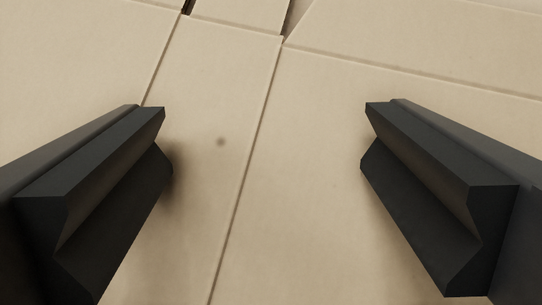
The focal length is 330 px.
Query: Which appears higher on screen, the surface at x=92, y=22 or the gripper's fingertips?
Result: the surface at x=92, y=22
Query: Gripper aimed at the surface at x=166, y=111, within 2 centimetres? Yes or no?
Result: no
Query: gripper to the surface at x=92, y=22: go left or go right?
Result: left
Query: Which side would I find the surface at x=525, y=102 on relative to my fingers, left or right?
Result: right
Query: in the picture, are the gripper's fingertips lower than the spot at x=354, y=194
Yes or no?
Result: no
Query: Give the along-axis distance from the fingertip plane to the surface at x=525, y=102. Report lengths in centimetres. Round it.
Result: 1
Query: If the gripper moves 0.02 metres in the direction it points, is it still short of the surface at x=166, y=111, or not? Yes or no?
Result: no
